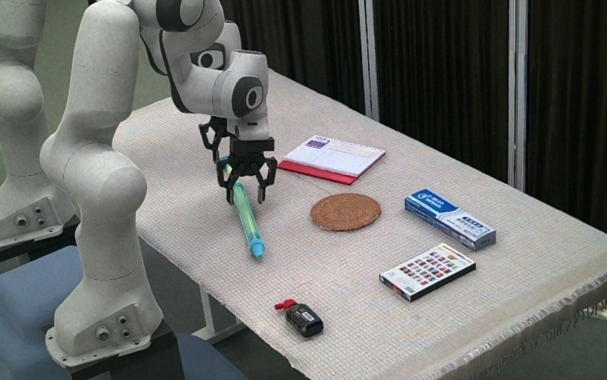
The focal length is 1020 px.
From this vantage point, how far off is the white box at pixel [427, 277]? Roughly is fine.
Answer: ~7 feet
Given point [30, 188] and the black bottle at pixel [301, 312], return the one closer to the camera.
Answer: the black bottle at pixel [301, 312]
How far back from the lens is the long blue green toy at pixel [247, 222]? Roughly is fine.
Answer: ~7 feet
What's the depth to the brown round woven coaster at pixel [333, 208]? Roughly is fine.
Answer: ~7 feet
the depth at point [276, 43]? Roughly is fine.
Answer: ~10 feet
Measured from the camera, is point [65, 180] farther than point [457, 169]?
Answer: no
